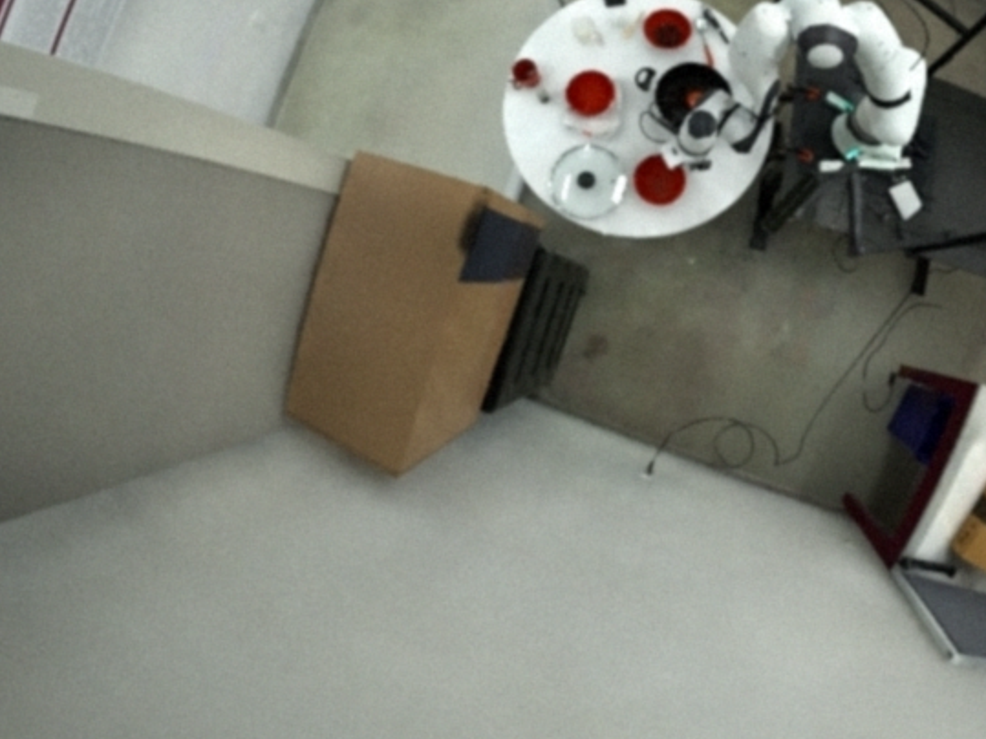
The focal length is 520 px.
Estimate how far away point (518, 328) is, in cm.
149.4
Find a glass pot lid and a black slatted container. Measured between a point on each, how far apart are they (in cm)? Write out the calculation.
Glass pot lid: at (582, 189), depth ≈ 159.5 cm
Black slatted container: at (529, 353), depth ≈ 169.6 cm
Gap across the image ≈ 55.0 cm
Depth gap = 169.6 − 159.5 = 10.1 cm
Distance = √(gap across the image² + depth gap²) = √(55.0² + 10.1²) = 55.9 cm
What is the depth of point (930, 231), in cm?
122.0
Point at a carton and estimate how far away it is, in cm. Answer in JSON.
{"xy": [368, 368], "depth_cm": 108.3}
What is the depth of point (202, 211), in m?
0.789
